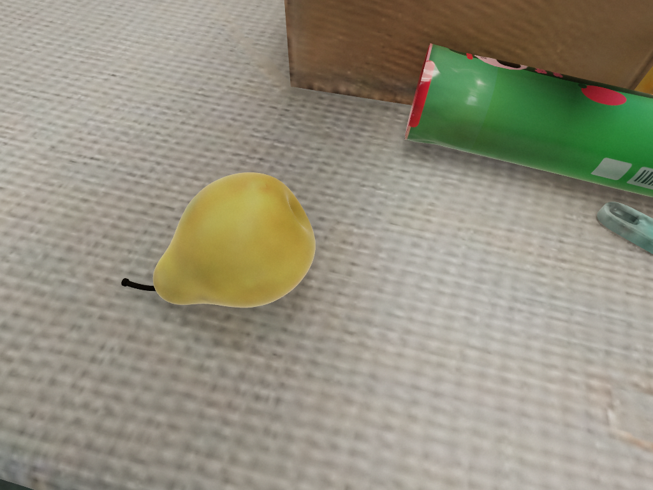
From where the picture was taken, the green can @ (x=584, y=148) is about 11.4 inches away.
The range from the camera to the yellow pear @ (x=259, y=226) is 7.9 inches.
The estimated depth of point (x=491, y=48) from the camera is 12.9 inches.
